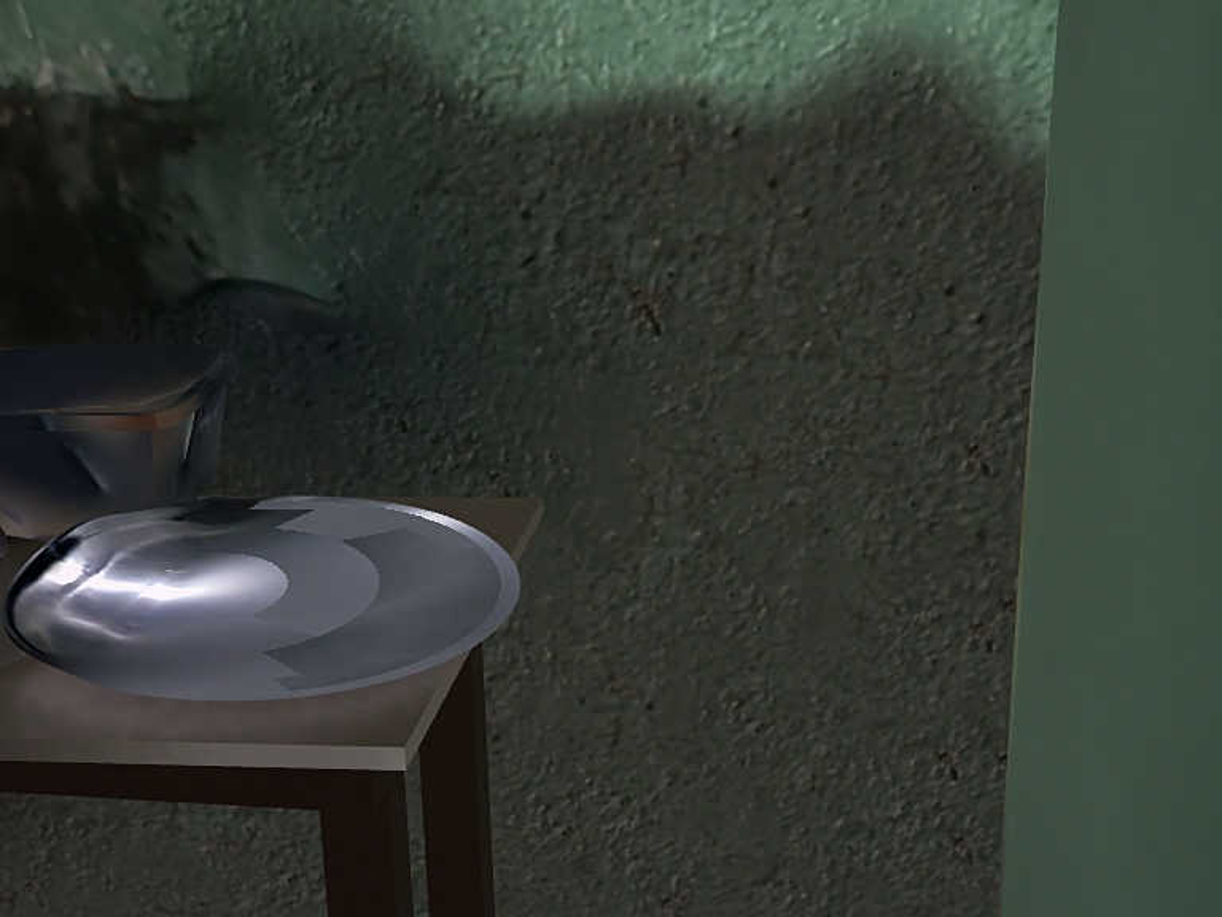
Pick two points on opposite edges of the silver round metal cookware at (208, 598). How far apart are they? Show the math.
Physical span ≈ 28.1 cm
Edge pixels: (5, 598), (518, 598)
Span in the image = 518 - 5 = 513 px
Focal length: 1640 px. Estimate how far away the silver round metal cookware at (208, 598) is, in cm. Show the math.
Depth = focal length * physical span / span in the image = 1640 * 28.1 / 513 = 89.8 cm
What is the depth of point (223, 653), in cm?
86.2
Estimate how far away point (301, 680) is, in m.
0.819
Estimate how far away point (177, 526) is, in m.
1.026
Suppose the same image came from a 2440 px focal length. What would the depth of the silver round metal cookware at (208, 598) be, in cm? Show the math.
Depth = focal length * physical span / span in the image = 2440 * 28.1 / 513 = 133.7 cm
